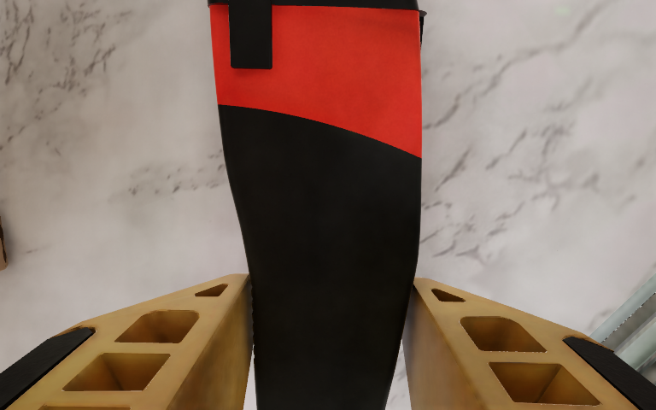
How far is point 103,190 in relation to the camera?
126 millimetres

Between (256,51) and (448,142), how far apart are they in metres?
0.07

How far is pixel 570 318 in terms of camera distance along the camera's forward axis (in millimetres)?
121

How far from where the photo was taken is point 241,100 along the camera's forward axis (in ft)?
0.22

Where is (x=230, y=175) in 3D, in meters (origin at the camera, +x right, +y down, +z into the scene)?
(-0.019, -0.006, 0.071)

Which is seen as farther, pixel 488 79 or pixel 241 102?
pixel 488 79

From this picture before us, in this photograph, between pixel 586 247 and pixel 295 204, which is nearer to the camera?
pixel 295 204

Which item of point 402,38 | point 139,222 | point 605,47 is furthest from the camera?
point 139,222

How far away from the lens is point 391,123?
67mm

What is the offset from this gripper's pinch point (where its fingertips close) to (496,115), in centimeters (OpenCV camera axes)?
(5.2, -4.9, 1.9)

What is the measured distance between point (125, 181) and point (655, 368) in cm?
21.6

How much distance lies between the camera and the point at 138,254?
13.0 centimetres

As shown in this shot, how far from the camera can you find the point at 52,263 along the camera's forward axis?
133 millimetres

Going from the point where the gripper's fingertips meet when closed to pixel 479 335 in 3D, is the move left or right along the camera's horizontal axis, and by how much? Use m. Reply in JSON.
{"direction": "right", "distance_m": 0.029}

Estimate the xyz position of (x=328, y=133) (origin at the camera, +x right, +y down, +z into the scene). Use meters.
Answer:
(0.000, -0.013, 0.067)

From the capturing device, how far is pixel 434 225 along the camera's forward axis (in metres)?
0.12

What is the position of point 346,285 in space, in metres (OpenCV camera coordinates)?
(0.004, 0.017, 0.075)

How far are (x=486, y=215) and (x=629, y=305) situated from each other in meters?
0.07

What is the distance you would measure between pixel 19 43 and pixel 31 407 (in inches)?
5.02

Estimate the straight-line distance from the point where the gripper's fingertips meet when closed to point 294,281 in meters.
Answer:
0.02

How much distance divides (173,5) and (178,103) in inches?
1.18

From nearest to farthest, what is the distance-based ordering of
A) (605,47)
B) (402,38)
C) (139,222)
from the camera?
(402,38) → (605,47) → (139,222)

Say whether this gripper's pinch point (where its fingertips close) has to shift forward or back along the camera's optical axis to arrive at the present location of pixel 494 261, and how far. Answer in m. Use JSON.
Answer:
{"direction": "forward", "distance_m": 0.028}

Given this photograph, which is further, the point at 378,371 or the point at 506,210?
the point at 506,210

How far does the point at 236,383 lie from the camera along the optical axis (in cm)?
7.4

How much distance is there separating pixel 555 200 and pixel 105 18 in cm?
15.6

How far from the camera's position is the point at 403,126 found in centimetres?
6.7
